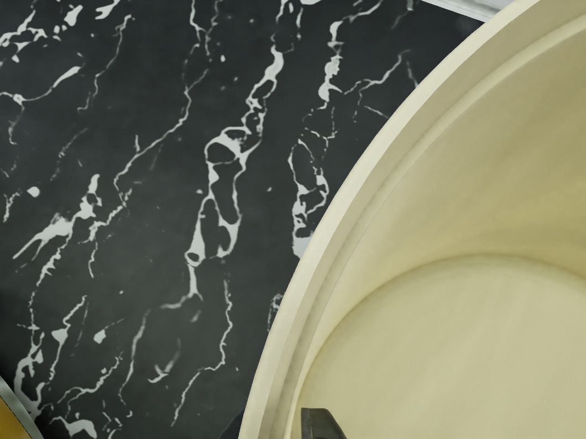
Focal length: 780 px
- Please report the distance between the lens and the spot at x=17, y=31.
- 18.2 inches.
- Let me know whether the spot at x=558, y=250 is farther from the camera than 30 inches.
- Nope.
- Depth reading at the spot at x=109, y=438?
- 16.1 inches.
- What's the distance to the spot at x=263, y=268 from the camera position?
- 17.1 inches.
